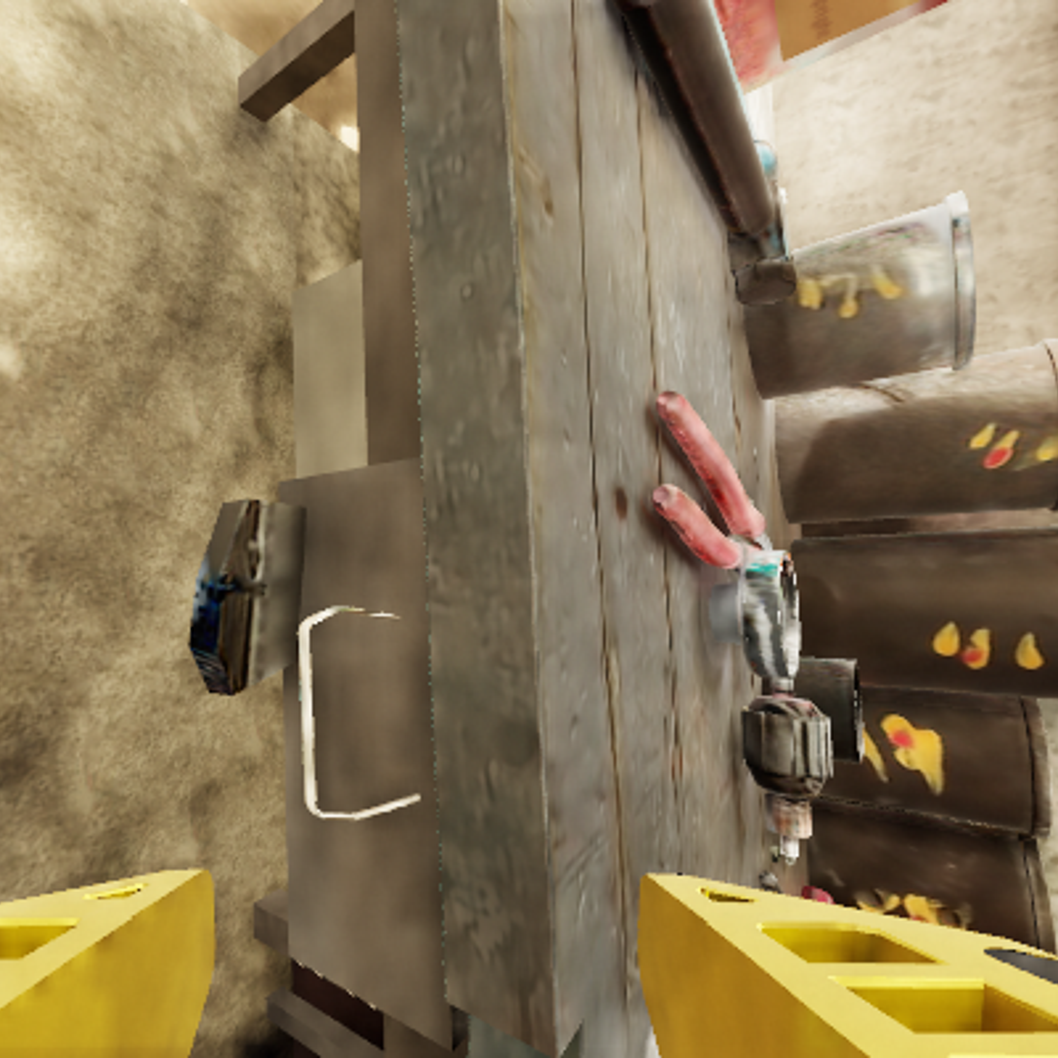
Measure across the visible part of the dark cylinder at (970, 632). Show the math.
Actual size ≈ 11.3 cm
Edge pixels: (964, 531), (974, 692)
Size in pixels = √((974 - 964)² + (692 - 531)²) = 161 px
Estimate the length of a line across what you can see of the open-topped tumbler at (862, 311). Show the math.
Actual size ≈ 9.2 cm
Edge pixels: (851, 233), (873, 380)
Size in pixels = √((873 - 851)² + (380 - 233)²) = 149 px
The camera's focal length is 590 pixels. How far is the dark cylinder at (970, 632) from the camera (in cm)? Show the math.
Depth = focal length · actual size / size in pixels = 590 · 11.3 / 161 = 41.4 cm
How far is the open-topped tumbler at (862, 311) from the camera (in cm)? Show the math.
Depth = focal length · actual size / size in pixels = 590 · 9.2 / 149 = 36.4 cm
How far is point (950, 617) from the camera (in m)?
0.404
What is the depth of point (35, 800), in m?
0.693
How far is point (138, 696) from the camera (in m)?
0.793
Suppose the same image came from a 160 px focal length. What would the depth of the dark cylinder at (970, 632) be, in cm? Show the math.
Depth = focal length · actual size / size in pixels = 160 · 11.3 / 161 = 11.2 cm
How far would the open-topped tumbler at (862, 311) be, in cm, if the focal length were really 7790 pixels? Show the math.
Depth = focal length · actual size / size in pixels = 7790 · 9.2 / 149 = 481.0 cm
